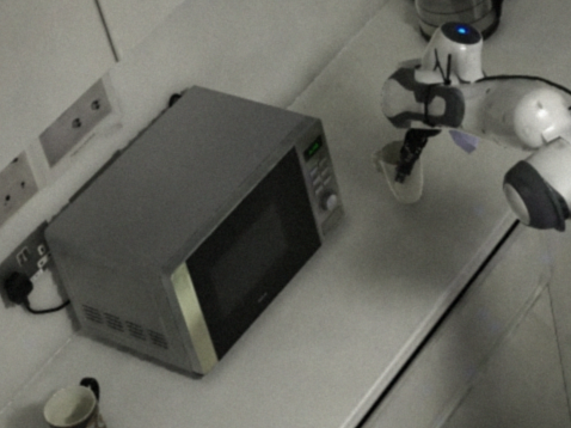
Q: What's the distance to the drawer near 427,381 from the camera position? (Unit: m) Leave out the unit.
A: 3.0
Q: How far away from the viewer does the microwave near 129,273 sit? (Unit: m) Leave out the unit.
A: 2.9
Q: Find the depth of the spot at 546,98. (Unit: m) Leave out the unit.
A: 2.5
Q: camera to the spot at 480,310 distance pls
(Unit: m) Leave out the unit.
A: 3.1
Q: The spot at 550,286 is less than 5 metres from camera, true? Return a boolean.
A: True
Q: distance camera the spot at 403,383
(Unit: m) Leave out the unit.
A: 3.0
